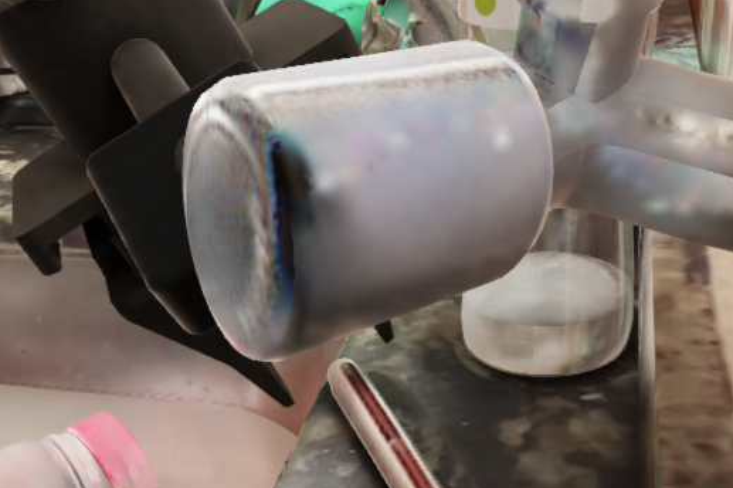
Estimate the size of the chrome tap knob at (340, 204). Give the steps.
Real span ~ 5.2 cm
Endpoints: (187, 229), (554, 171)
Span in pixels = sqrt((554 - 187)**2 + (229 - 171)**2) = 372 px
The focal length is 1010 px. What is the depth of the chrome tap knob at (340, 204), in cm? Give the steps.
Distance from the camera = focal length * real span / span in pixels = 1010 * 5.2 / 372 = 14.1 cm
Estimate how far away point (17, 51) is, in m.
0.253
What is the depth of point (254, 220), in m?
0.127
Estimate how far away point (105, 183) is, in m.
0.203
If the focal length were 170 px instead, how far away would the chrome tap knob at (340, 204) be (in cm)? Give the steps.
Distance from the camera = focal length * real span / span in pixels = 170 * 5.2 / 372 = 2.4 cm
